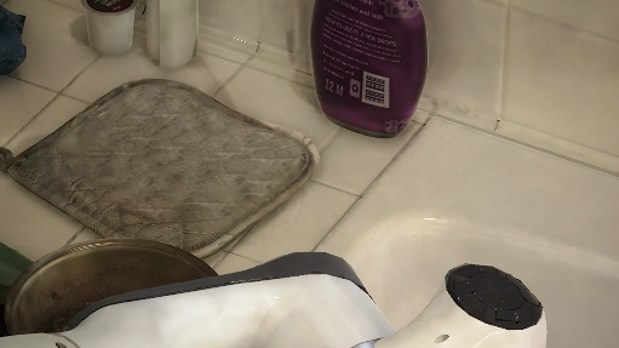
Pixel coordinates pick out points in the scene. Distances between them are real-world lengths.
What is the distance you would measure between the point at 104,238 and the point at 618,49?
1.400 ft

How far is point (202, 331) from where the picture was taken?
204.9 cm

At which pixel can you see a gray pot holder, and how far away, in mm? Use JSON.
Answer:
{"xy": [244, 170], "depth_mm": 2451}

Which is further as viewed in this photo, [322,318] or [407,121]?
[407,121]

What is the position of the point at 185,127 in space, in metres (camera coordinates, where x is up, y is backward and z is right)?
(0.037, -2.496, -0.100)

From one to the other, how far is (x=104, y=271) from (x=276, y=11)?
0.357 metres

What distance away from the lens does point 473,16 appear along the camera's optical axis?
2.471 metres

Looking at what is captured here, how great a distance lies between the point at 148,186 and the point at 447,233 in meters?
0.239

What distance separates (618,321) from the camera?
2.407m

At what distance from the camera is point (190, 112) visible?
251.4 cm

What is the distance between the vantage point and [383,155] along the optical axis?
8.155ft

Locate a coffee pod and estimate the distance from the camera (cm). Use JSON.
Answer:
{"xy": [103, 4], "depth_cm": 256.9}

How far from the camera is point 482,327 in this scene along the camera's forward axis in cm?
204.6

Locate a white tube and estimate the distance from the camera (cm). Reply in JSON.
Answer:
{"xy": [179, 32], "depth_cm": 255.6}

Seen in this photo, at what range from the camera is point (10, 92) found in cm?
254.3

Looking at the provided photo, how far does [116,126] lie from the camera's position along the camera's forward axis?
249.6 centimetres

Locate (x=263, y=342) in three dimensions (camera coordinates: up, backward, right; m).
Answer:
(-0.114, -2.088, -0.031)

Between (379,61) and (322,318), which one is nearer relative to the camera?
(322,318)

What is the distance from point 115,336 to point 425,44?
597 mm
